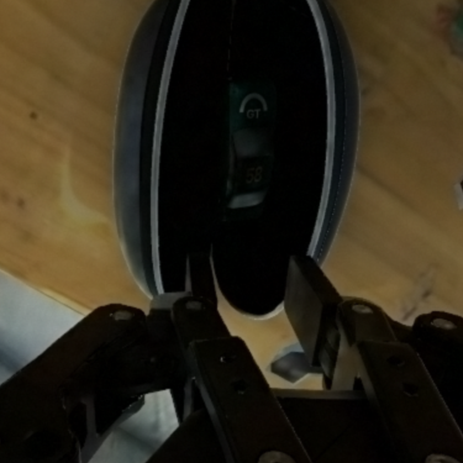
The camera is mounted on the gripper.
is the green toy car at <240, 120> thinner than 1 cm across
Return JSON.
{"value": false}
What's the depth of the green toy car at <240, 120> in this frame? Report lengths in cm. Return JSON.
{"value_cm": 22.0}
